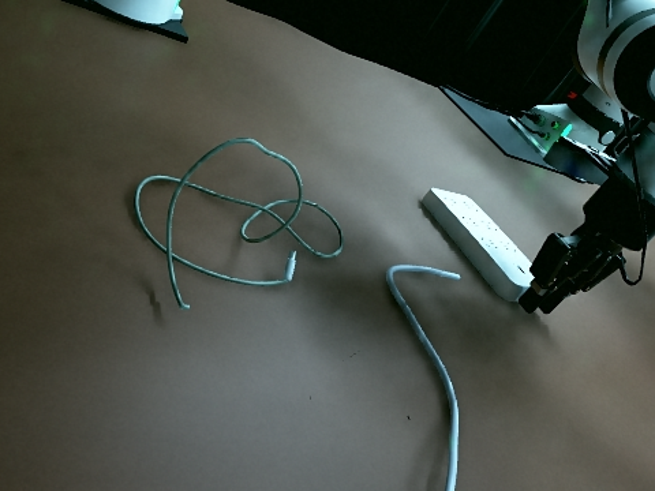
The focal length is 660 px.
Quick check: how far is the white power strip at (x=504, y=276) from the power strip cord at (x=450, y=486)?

14.7 in

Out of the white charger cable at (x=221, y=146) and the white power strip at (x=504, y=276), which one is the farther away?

the white power strip

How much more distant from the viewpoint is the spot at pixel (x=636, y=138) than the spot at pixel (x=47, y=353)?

12.6 in

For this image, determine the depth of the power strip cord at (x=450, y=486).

17.8 in

